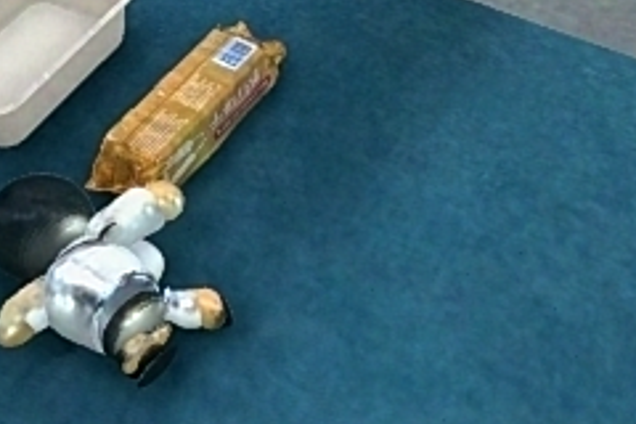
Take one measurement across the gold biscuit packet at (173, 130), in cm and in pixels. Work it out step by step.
Physical size ≈ 17.0 cm
Edge pixels: (111, 193), (262, 42)
Size in the image = √((262 - 111)² + (193 - 42)²) = 214 px
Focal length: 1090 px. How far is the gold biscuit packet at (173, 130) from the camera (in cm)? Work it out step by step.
Depth = focal length · physical size / size in the image = 1090 · 17.0 / 214 = 86.6 cm
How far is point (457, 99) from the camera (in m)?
0.946
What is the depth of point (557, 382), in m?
0.765
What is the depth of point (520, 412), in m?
0.747
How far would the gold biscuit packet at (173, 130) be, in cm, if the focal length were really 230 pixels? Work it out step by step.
Depth = focal length · physical size / size in the image = 230 · 17.0 / 214 = 18.3 cm
